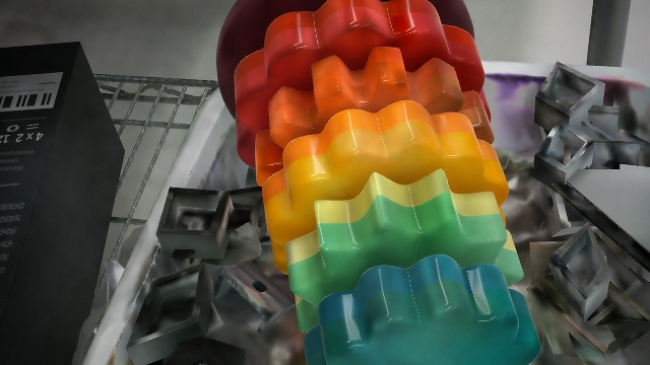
Q1. The surface at (393, 207) or the surface at (507, 202), which one's closer? Tell me briefly.
A1. The closer one is the surface at (393, 207).

Q2. Could you work out the distance between the surface at (614, 136) and the dark grey bracket near (190, 291)? Tell me briefly.
A2. I'd say 10.4 in.

Q3. I need to know: is the surface at (117, 140) nearer the camera than the dark grey bracket near (190, 291) is?
A3. No

